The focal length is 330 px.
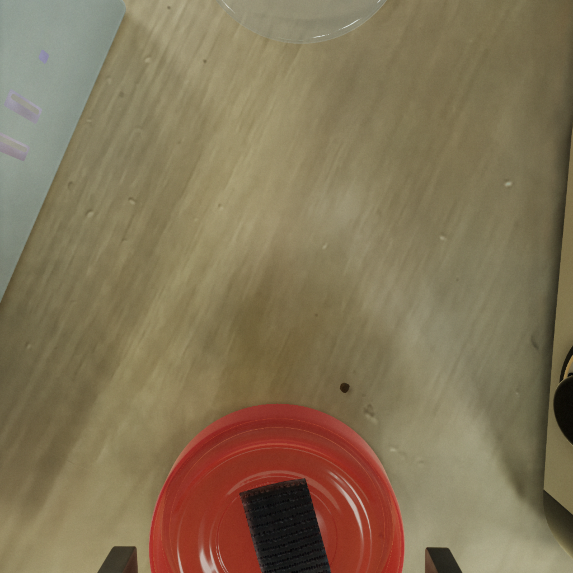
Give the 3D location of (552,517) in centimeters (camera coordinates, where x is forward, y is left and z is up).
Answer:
(11.5, -9.3, -8.1)

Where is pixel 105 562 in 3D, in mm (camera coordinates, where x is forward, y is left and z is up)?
(92, 51, -78)

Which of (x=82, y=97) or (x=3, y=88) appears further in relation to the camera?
(x=82, y=97)

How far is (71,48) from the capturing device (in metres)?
0.107

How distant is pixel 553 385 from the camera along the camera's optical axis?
0.116 meters

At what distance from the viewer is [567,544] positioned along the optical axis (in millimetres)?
111

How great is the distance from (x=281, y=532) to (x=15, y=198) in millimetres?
149

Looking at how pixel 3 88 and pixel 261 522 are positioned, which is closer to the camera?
pixel 3 88

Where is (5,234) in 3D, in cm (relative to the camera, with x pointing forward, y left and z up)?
(11.4, 9.8, 1.8)

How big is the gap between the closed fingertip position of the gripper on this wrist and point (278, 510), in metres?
0.009

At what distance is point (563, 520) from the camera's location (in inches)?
4.32

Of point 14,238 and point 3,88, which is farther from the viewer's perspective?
point 14,238

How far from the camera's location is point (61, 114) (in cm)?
11.4

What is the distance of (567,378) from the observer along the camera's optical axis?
86 millimetres

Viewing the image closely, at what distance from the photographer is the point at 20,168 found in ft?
0.357

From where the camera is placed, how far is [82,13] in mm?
105

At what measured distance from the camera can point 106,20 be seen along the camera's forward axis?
11.5 centimetres

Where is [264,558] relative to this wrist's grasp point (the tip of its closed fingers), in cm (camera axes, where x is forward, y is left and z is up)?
(0.5, 0.6, -1.0)

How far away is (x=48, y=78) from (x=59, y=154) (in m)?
0.025

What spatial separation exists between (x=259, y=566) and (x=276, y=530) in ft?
0.048

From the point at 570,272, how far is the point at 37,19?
7.15 inches

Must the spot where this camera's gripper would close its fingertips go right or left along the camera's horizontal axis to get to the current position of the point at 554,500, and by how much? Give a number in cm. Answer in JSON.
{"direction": "right", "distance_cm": 9.4}

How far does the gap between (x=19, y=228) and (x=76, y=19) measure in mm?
72
